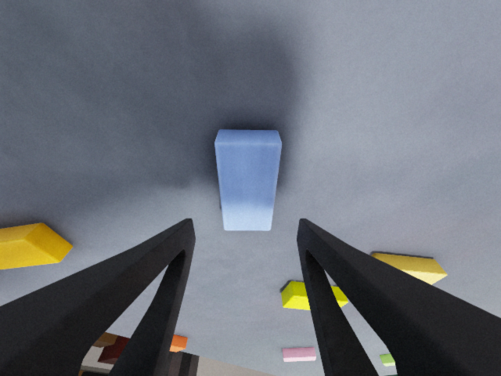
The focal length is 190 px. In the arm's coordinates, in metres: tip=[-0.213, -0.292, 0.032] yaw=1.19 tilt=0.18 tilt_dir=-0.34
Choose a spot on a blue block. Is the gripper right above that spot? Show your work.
Blue block: at (240, 177)
Where the gripper would land: (246, 205)
Error right in the image ≈ -0.002 m
Error up in the image ≈ 0.019 m
Image right, in the arm's axes = (cos(yaw), sin(yaw)) = (cos(1.19), sin(1.19)) = (0.372, 0.928)
Image up, in the arm's axes = (-sin(yaw), cos(yaw)) = (-0.928, 0.372)
Move = error right × image right + error up × image up = -0.002 × (0.372, 0.928) + 0.019 × (-0.928, 0.372) = (-0.018, 0.005) m
Goal = tip + move = (-0.213, -0.292) + (-0.018, 0.005) = (-0.231, -0.287) m
Length of the move = √((-0.018)² + 0.005²) = 0.019 m
Lined up (within 0.02 m)? 0.019 < 0.02, so yes
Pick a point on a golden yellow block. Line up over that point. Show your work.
Golden yellow block: at (41, 240)
Where the gripper would land: (246, 205)
Error right in the image ≈ -0.146 m
Error up in the image ≈ -0.037 m
Image right, in the arm's axes = (cos(yaw), sin(yaw)) = (cos(1.19), sin(1.19)) = (0.372, 0.928)
Image up, in the arm's axes = (-sin(yaw), cos(yaw)) = (-0.928, 0.372)
Move = error right × image right + error up × image up = -0.146 × (0.372, 0.928) + (-0.037) × (-0.928, 0.372) = (-0.020, -0.149) m
Goal = tip + move = (-0.213, -0.292) + (-0.020, -0.149) = (-0.233, -0.441) m
Length of the move = √((-0.020)² + (-0.149)²) = 0.150 m
Lined up before moving (within 0.02 m)? 0.150 ≥ 0.02, so no
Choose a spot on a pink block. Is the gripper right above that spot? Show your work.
Pink block: at (302, 355)
Where the gripper would land: (246, 205)
Error right in the image ≈ 0.099 m
Error up in the image ≈ -0.390 m
Image right, in the arm's axes = (cos(yaw), sin(yaw)) = (cos(1.19), sin(1.19)) = (0.372, 0.928)
Image up, in the arm's axes = (-sin(yaw), cos(yaw)) = (-0.928, 0.372)
Move = error right × image right + error up × image up = 0.099 × (0.372, 0.928) + (-0.390) × (-0.928, 0.372) = (0.399, -0.053) m
Goal = tip + move = (-0.213, -0.292) + (0.399, -0.053) = (0.186, -0.345) m
Length of the move = √(0.399² + (-0.053)²) = 0.403 m
Lined up (within 0.02 m)? 0.403 ≥ 0.02, so no
